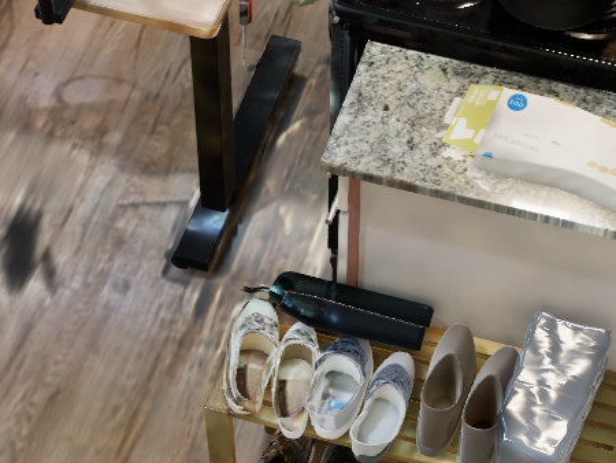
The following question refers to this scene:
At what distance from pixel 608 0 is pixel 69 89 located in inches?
62.06

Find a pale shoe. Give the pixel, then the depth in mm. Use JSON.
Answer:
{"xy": [253, 354], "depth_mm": 2918}

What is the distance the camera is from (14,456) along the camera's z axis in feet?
10.933

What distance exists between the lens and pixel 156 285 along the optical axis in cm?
358.8

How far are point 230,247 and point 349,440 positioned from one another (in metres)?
0.909

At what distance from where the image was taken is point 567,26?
8.995 feet

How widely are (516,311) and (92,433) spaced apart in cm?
96.0

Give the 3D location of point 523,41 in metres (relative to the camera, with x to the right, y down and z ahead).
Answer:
(0.350, -0.307, 2.754)

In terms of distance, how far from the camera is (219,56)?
3.262 m

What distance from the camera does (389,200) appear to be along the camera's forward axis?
2.743 meters

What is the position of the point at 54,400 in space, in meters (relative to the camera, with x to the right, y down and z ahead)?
(-0.509, 0.339, 3.412)

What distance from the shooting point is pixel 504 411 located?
268.1 centimetres

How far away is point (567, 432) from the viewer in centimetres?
265.9

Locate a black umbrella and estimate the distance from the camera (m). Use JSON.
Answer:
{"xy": [359, 319], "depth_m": 2.879}

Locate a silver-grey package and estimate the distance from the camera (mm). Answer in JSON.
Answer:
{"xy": [523, 456], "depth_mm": 2652}

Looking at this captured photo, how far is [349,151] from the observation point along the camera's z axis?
105.93 inches

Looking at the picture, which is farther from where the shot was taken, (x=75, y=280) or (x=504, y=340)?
(x=75, y=280)

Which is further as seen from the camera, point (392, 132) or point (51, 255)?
point (51, 255)

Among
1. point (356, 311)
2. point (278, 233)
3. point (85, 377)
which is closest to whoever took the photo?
point (356, 311)

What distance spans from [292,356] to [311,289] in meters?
0.123
